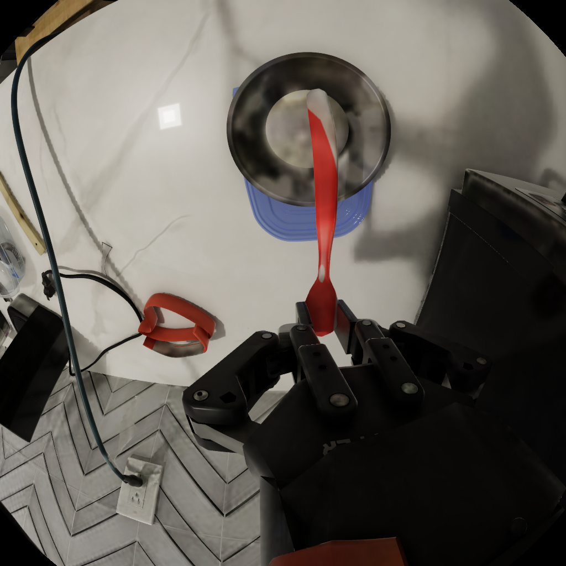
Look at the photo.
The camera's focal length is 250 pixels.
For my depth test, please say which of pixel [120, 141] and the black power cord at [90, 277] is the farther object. The black power cord at [90, 277]
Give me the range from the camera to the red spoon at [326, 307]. Around 164 millimeters
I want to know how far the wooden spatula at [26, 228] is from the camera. Around 230 millimeters
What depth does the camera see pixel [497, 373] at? Around 150 millimeters
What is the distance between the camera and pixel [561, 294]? Around 87 millimeters
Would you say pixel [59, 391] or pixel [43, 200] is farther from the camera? Pixel [59, 391]
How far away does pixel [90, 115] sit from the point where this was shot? Around 168 millimeters
